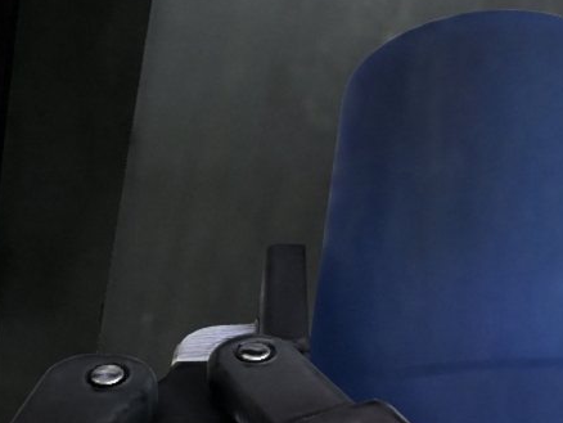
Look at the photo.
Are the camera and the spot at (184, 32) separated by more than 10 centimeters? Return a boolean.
True
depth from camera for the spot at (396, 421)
9.8 centimeters.
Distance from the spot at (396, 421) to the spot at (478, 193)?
4.9 centimeters.
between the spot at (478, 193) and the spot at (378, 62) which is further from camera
The spot at (378, 62).
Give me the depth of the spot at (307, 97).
22.9 centimeters.
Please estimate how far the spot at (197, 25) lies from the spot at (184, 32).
0.4 centimeters.
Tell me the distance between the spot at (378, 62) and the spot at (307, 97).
6.6 centimeters.
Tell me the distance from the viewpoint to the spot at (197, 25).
22.7 centimeters.
